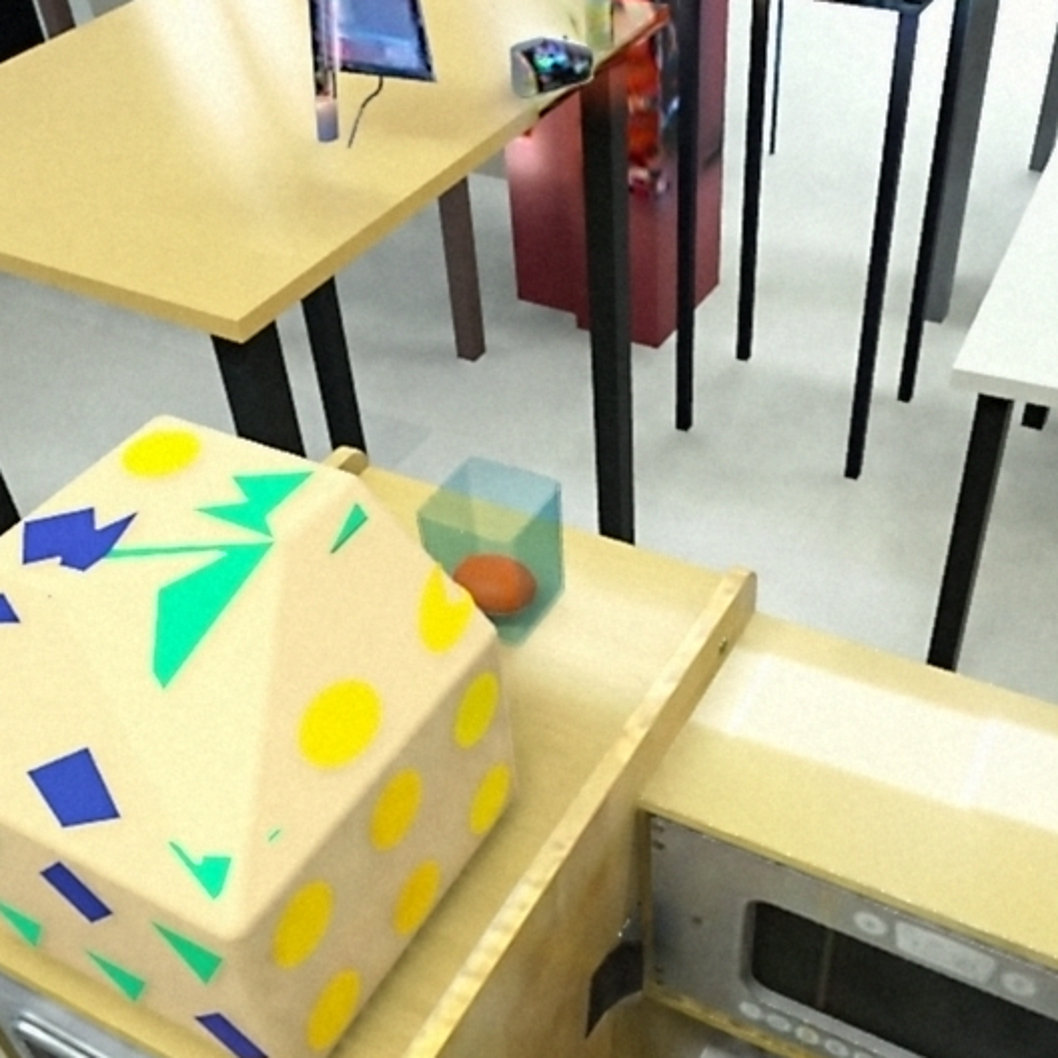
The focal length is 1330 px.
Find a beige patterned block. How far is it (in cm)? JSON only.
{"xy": [175, 668], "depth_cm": 50.2}
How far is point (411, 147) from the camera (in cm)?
140.4
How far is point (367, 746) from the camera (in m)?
0.519
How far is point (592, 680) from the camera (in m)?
0.708
